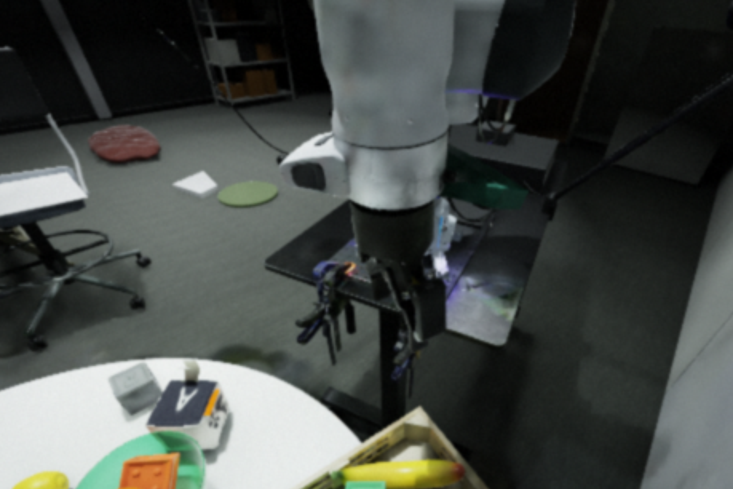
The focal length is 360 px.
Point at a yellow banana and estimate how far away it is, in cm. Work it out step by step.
Location: (411, 473)
Opposite edges: (340, 479), (464, 472)
Apparent size = √((464 − 340)² + (479 − 472)²) = 124 px
Physical size ≈ 17.3 cm
Depth = focal length × physical size / apparent size = 360 × 17.3 / 124 = 50.2 cm
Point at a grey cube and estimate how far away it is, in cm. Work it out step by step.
Location: (138, 384)
Opposite edges: (126, 369), (145, 407)
Apparent size = √((145 − 126)² + (407 − 369)²) = 42 px
Physical size ≈ 7.3 cm
Depth = focal length × physical size / apparent size = 360 × 7.3 / 42 = 62.6 cm
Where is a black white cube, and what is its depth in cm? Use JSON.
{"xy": [198, 401], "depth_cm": 54.7}
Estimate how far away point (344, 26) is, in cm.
20.2
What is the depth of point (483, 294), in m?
0.817
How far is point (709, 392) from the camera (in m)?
1.110
